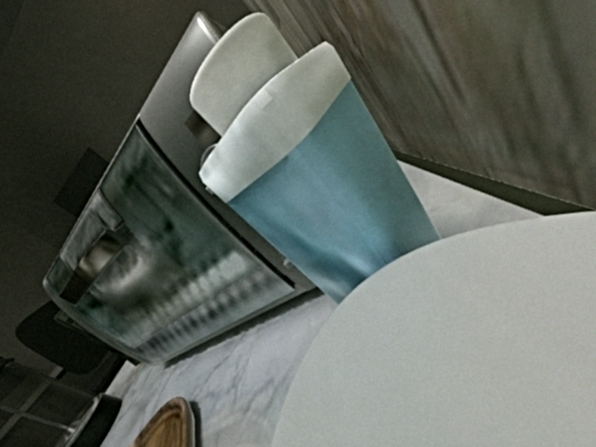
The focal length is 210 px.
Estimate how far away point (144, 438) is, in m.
0.229
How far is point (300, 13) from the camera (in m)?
0.253
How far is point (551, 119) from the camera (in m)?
0.096
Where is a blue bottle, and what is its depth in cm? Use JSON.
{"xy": [351, 182], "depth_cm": 6.5}
